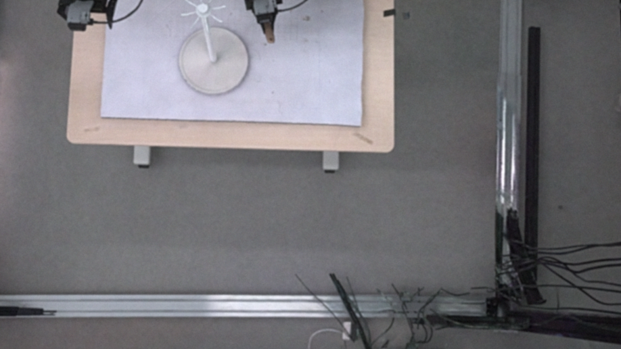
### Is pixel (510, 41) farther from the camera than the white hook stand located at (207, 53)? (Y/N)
Y

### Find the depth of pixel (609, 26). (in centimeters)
It's 314 cm away.

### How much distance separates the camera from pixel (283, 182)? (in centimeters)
295 cm or so.

